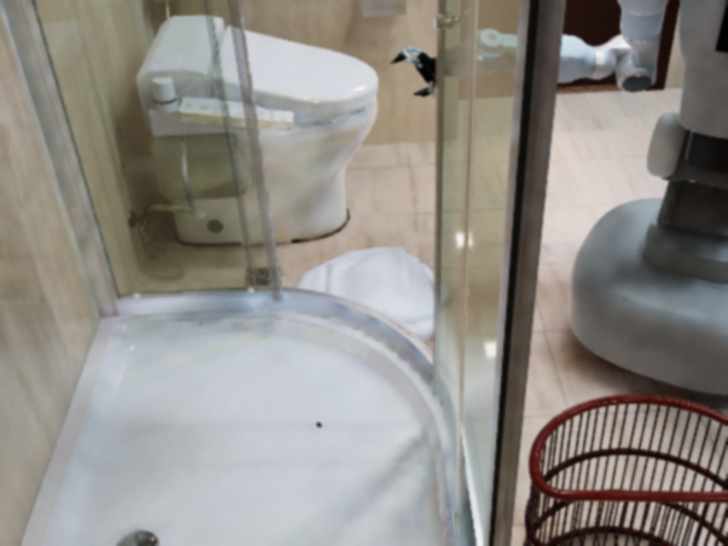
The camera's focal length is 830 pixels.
the glass shower door seen at column 457, row 34 z distance from camera: 1.19 metres
lens-to-point column 285, row 255 distance: 2.57 metres
the hamper seen at column 718, row 498 depth value: 1.29 metres
